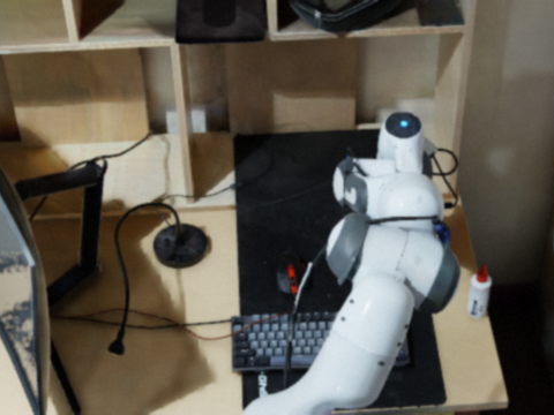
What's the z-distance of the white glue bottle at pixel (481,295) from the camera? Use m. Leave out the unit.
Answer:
2.51
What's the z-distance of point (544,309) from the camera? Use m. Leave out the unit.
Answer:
3.42
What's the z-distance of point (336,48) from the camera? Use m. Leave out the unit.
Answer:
2.78
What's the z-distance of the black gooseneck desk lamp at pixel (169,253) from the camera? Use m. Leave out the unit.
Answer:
2.68
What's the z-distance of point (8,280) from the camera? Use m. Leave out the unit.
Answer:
2.20
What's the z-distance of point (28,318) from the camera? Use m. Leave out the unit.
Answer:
2.13
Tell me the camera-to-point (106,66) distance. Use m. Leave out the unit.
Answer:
2.78
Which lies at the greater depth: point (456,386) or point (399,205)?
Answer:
point (456,386)
